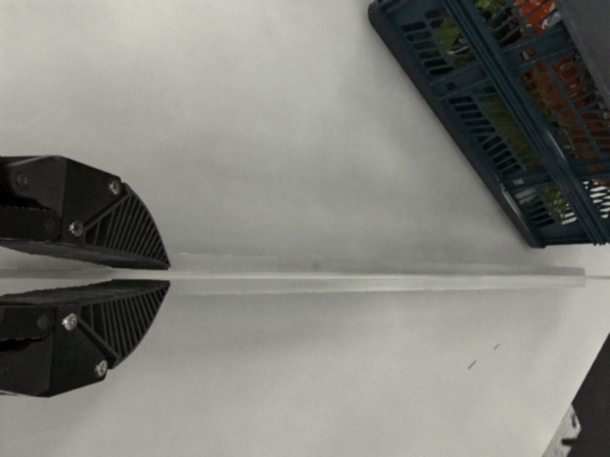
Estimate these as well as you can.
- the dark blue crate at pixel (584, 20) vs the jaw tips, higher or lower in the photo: higher
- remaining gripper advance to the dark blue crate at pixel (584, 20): 3 inches
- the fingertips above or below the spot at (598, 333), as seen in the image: above
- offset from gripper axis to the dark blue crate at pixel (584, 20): right 9 inches / up 6 inches
